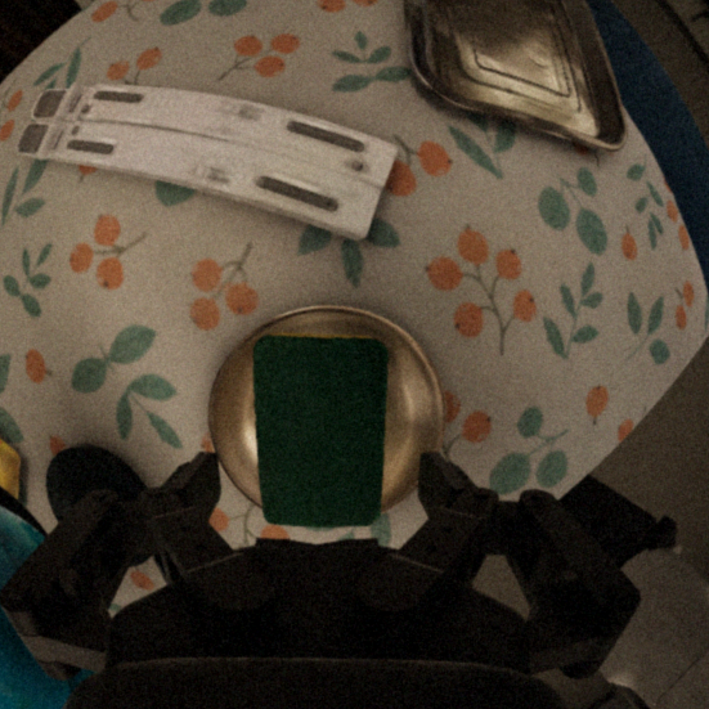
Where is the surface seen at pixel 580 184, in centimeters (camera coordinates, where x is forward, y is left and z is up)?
(20.8, -17.1, 12.7)

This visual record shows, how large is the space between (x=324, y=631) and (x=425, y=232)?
0.201m

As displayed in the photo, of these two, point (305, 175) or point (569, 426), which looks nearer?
point (305, 175)

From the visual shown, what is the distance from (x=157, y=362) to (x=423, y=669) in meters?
0.217

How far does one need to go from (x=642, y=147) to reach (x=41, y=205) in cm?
49.9

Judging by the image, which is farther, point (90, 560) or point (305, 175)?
point (305, 175)

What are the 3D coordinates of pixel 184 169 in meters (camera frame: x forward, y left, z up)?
(0.167, 0.095, 0.106)

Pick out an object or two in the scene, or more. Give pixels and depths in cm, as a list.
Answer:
- white folding laptop stand (182,144): 16.4 cm
- green sponge (312,481): 17.9 cm
- silver rectangular metal tray (528,23): 18.5 cm

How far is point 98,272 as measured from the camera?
0.606ft

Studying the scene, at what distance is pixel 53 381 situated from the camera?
18.9 centimetres

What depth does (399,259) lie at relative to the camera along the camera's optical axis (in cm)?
20.3

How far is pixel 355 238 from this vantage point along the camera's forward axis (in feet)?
0.631

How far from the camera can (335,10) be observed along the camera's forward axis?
176 mm

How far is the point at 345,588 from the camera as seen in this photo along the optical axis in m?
0.062

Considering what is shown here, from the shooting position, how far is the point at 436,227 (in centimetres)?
20.3

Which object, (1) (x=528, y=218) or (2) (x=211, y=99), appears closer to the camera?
(2) (x=211, y=99)

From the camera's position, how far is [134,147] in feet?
0.527

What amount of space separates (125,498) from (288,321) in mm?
166
